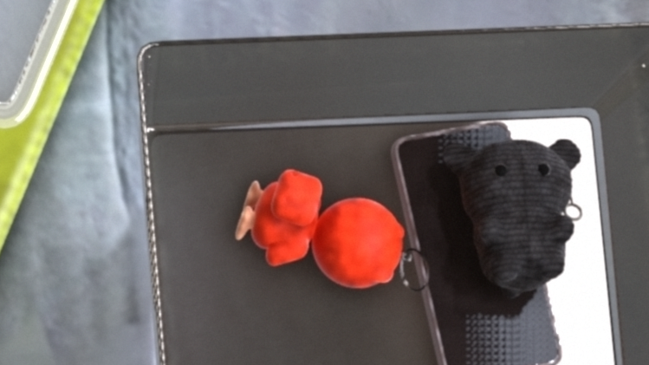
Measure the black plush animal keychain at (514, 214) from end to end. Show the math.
Physical span ≈ 8.3 cm
Opposite edges: (511, 139), (518, 294)
Span in pixels = √((518 − 511)² + (294 − 139)²) = 155 px
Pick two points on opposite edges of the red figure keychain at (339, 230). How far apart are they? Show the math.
Physical span ≈ 4.3 cm
Opposite edges: (326, 275), (349, 198)
Span in pixels = √((349 − 326)² + (275 − 198)²) = 80 px
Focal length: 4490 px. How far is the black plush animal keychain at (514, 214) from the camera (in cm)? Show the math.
Depth = focal length × physical span / span in pixels = 4490 × 8.3 / 155 = 240.4 cm
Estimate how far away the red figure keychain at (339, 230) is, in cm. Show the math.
Depth = focal length × physical span / span in pixels = 4490 × 4.3 / 80 = 241.3 cm
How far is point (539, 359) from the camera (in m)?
2.417
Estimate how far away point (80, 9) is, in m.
2.404
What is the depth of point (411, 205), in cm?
242.4
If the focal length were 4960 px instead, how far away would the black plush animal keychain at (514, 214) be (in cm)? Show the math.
Depth = focal length × physical span / span in pixels = 4960 × 8.3 / 155 = 265.6 cm
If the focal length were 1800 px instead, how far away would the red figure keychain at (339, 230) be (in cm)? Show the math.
Depth = focal length × physical span / span in pixels = 1800 × 4.3 / 80 = 96.8 cm
